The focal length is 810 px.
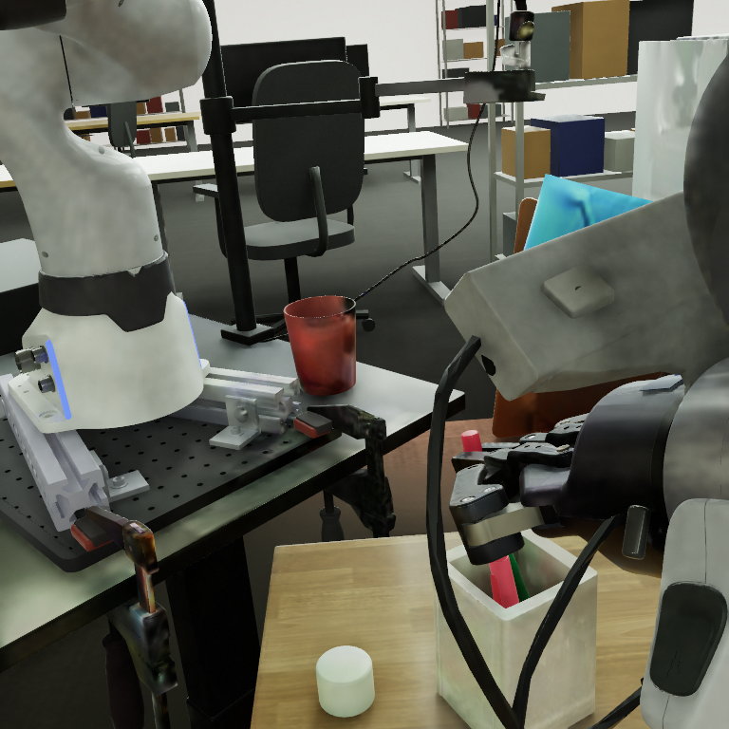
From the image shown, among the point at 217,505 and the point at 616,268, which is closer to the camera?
the point at 616,268

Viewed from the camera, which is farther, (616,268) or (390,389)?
(390,389)

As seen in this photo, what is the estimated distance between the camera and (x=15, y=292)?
114.1cm

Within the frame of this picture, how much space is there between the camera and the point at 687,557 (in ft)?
0.78

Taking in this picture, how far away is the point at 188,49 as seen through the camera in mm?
683

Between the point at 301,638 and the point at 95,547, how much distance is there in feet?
0.65

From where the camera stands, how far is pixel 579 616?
440 millimetres

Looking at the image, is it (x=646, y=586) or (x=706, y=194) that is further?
(x=646, y=586)

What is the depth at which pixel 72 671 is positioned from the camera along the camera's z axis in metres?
1.65

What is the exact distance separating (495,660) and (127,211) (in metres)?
0.49

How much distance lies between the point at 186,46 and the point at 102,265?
199 millimetres

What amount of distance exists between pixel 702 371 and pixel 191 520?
524mm

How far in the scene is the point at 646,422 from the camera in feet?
0.90

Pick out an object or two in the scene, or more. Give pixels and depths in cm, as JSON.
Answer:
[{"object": "red cup", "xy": [327, 336], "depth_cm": 89.2}]

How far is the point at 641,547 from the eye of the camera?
261mm

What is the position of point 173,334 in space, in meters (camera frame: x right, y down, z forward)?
(-0.182, -0.028, 0.772)

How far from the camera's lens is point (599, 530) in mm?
272

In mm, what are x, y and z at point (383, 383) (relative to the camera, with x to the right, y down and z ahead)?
(22, 22, 950)
